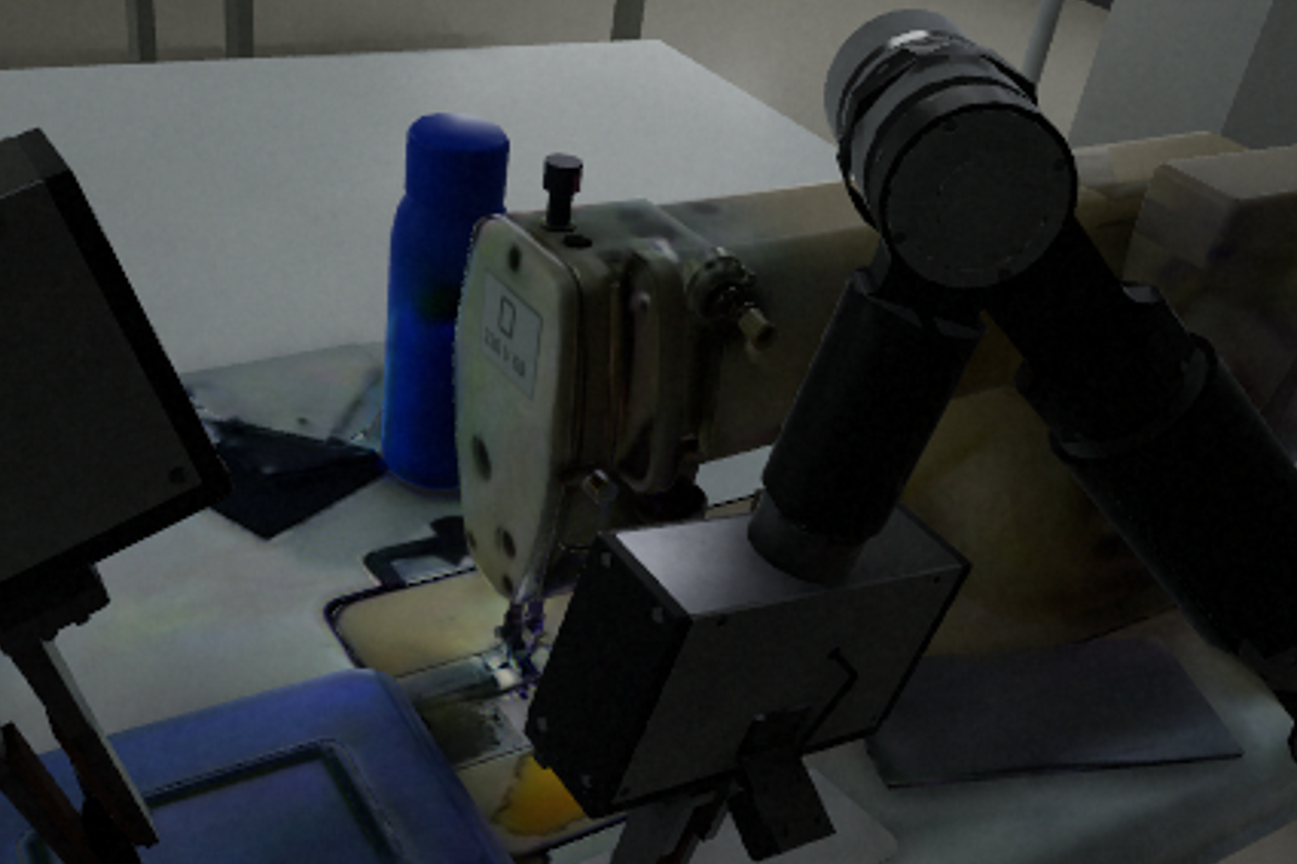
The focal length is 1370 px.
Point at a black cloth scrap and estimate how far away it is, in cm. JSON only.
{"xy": [315, 456], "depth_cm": 75.8}
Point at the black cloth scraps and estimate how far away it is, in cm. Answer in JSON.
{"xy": [279, 505], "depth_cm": 72.2}
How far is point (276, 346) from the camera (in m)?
0.858
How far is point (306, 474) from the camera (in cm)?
74.8
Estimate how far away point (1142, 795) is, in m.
0.640
